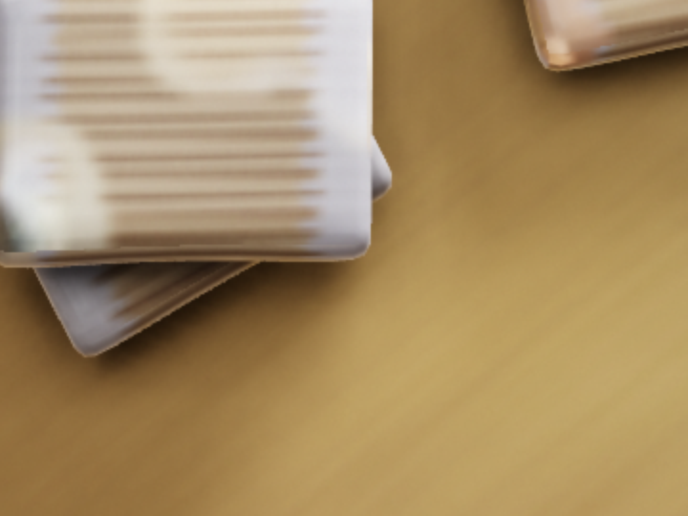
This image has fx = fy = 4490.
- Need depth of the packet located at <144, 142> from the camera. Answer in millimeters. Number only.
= 851
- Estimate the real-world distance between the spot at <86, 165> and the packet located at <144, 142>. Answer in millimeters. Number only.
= 12
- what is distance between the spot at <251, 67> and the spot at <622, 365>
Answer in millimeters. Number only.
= 96
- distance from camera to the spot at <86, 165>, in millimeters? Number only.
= 849
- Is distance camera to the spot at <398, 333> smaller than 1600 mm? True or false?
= True
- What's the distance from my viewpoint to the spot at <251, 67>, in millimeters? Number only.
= 854
